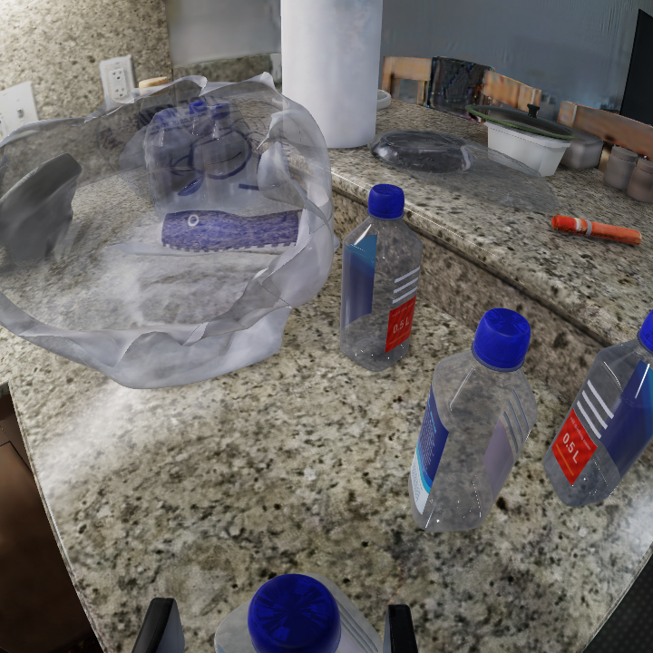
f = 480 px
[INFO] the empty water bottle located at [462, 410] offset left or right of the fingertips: right: 0.09 m
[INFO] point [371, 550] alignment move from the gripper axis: right: 0.05 m, down: 0.10 m
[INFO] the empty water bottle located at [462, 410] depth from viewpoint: 0.26 m
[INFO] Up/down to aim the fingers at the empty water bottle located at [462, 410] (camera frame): up
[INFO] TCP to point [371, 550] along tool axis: 0.18 m
